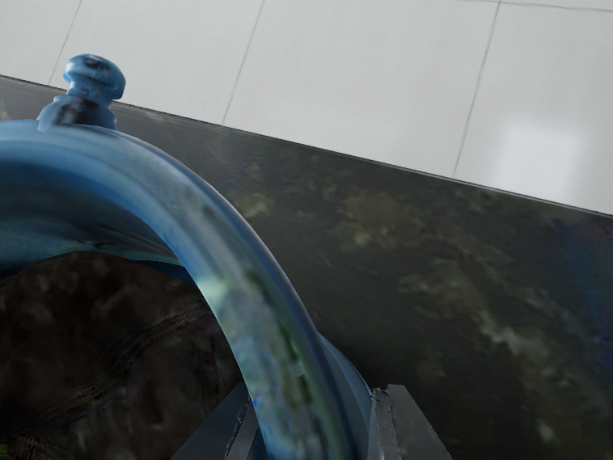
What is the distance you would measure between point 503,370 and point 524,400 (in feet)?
0.033

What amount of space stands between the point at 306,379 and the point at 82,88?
0.199ft

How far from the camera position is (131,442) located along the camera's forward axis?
0.122 meters

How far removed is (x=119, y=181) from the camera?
89mm

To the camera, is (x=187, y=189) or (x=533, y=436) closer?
(x=187, y=189)

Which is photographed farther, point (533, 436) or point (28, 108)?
point (28, 108)

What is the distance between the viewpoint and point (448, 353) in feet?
0.626

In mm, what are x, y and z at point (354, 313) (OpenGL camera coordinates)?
(16, -28, -204)

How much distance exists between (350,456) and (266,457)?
2.1 cm

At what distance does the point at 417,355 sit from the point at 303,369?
0.127 meters

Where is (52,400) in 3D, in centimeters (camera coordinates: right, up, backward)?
(-5.2, -3.5, -12.9)

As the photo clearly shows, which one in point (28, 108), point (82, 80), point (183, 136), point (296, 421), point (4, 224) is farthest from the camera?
point (28, 108)

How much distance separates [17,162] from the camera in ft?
0.324

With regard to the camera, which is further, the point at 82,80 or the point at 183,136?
the point at 183,136

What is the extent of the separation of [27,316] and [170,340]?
35 mm

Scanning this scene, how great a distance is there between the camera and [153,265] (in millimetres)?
162

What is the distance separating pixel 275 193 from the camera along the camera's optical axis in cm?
22.4

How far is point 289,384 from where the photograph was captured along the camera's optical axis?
2.91 inches

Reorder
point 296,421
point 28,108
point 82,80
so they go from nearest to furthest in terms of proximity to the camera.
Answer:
point 296,421, point 82,80, point 28,108

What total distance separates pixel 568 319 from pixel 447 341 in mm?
37

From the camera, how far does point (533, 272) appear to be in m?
0.188

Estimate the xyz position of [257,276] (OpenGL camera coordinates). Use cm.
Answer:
(-0.6, -0.6, -7.9)

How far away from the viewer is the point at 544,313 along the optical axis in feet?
0.603
